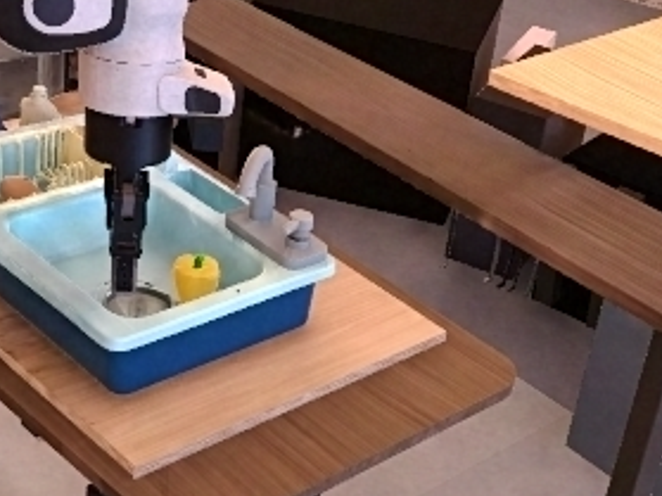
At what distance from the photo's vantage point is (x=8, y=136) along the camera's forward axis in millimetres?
1457

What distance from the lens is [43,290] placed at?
1.23 m

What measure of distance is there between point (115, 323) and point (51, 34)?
0.850 feet

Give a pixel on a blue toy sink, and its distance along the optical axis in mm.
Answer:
[24, 271], 1251 mm

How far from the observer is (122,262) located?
119.9 centimetres

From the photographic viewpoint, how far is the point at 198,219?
54.24 inches

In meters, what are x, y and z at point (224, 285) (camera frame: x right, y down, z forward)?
(-0.107, 0.038, 1.361)

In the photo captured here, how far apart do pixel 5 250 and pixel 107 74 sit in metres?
0.23

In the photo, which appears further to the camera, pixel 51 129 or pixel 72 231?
pixel 51 129

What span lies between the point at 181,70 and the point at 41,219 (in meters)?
0.27

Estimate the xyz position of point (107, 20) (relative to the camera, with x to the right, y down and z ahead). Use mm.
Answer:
(-177, -181, 1100)

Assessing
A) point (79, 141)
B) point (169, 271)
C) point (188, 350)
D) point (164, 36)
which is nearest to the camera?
point (164, 36)

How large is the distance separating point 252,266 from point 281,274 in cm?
4.2

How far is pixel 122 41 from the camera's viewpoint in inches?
44.60

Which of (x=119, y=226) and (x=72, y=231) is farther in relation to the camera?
(x=72, y=231)

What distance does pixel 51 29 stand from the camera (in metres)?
1.08

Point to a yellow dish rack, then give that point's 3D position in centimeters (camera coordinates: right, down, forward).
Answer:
(84, 174), at (-25.9, -7.7, 145.6)

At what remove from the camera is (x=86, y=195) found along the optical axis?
138.6cm

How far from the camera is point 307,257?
51.44 inches
